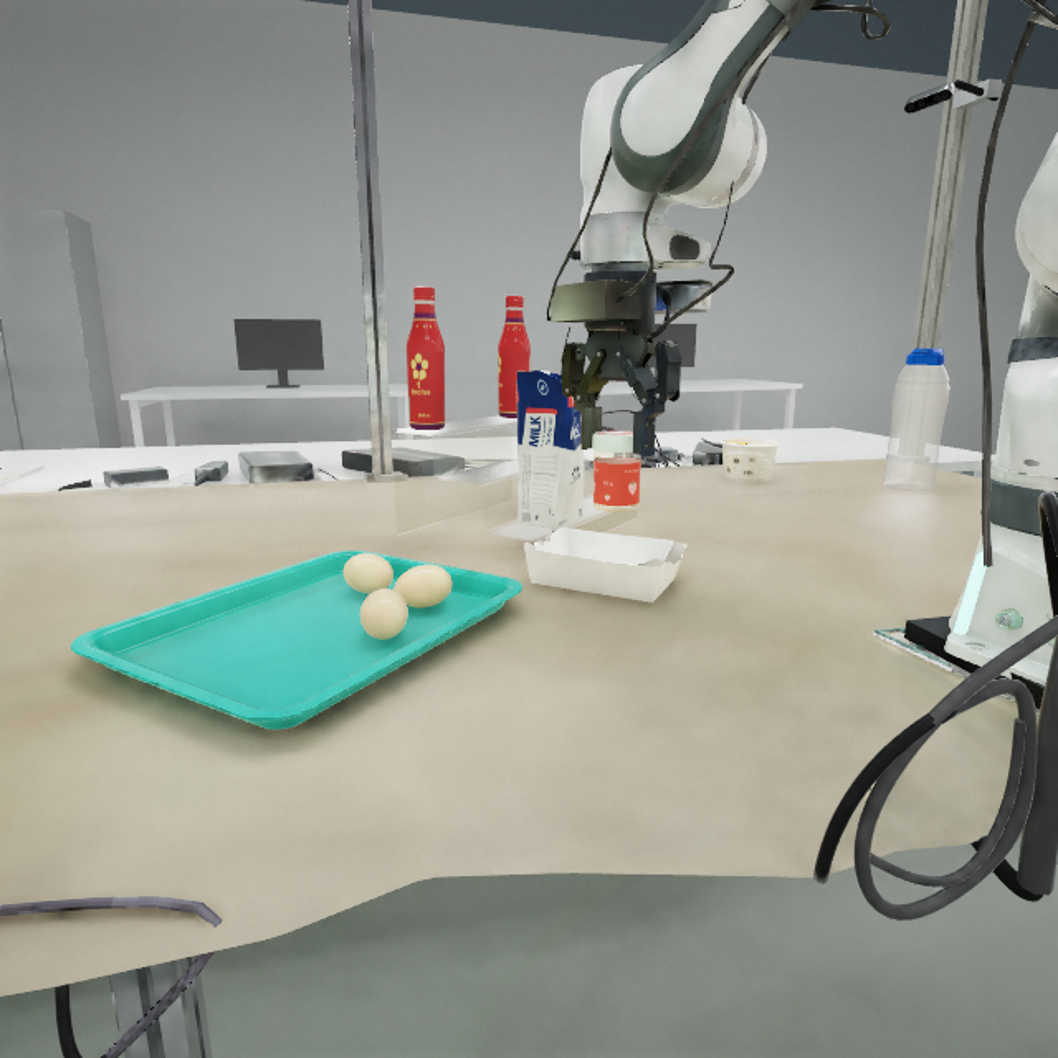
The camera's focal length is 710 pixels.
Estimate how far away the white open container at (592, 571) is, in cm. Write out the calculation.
Real size ≈ 16.2 cm
Opposite edges: (529, 571), (676, 571)
Size in the image = 676 - 529 = 147 px
Depth = focal length · real size / size in the image = 710 · 16.2 / 147 = 78.2 cm
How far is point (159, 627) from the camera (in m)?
0.645
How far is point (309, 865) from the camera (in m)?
0.368
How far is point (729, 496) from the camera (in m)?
1.272
